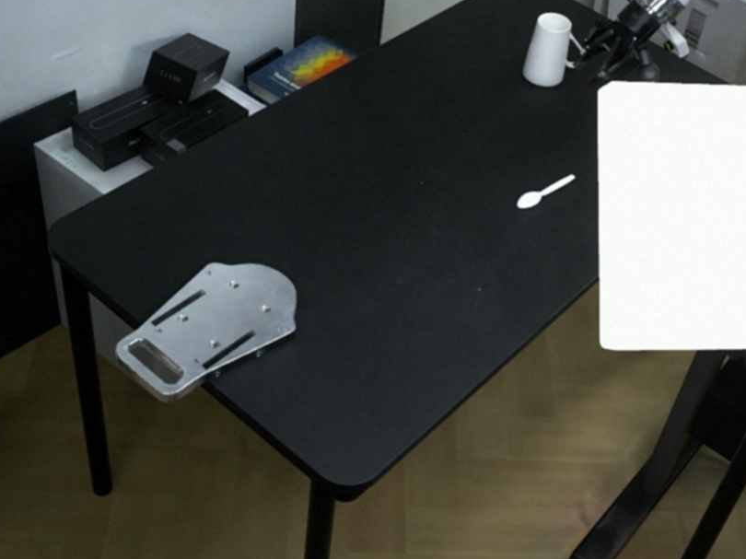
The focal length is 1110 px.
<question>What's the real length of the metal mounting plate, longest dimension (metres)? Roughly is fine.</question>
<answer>0.3 m</answer>
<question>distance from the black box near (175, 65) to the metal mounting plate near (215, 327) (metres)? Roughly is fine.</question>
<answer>0.8 m</answer>
